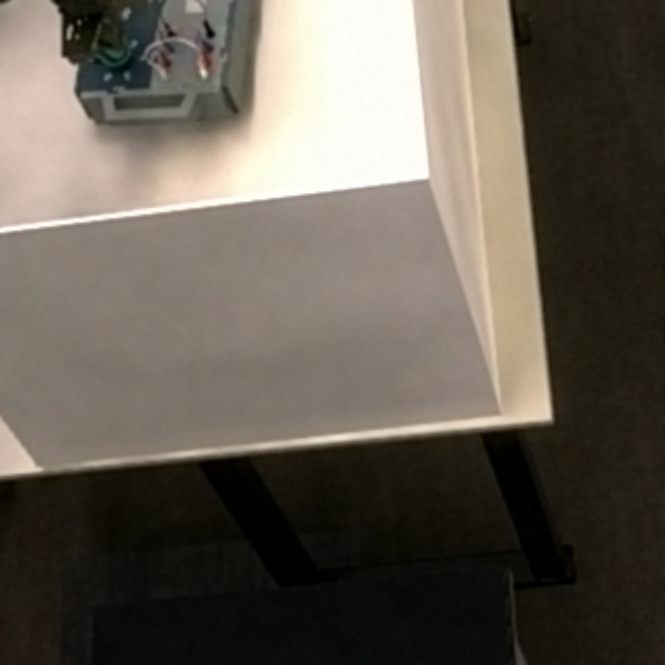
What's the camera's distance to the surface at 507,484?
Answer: Roughly 327 centimetres.
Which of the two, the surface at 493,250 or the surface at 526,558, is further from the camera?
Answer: The surface at 526,558.
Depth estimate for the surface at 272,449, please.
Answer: Roughly 302 centimetres.
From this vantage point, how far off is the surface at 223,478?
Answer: Roughly 322 centimetres.
